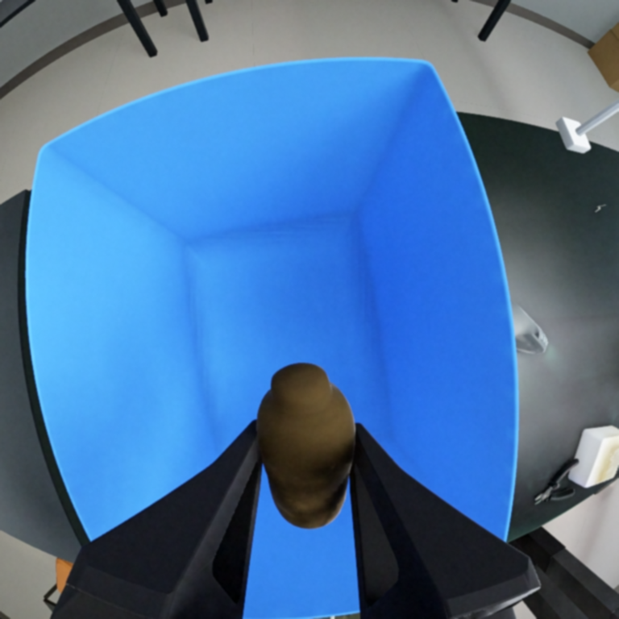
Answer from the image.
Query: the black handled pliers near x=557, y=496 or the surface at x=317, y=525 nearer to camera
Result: the surface at x=317, y=525
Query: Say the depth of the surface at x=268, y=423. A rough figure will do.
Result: 0.08m
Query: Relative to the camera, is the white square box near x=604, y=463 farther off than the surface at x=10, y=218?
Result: no
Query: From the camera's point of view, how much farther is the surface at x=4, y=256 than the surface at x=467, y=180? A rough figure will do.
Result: 0.18m
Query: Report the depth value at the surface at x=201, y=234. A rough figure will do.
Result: 0.27m
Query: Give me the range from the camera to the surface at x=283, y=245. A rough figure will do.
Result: 0.28m
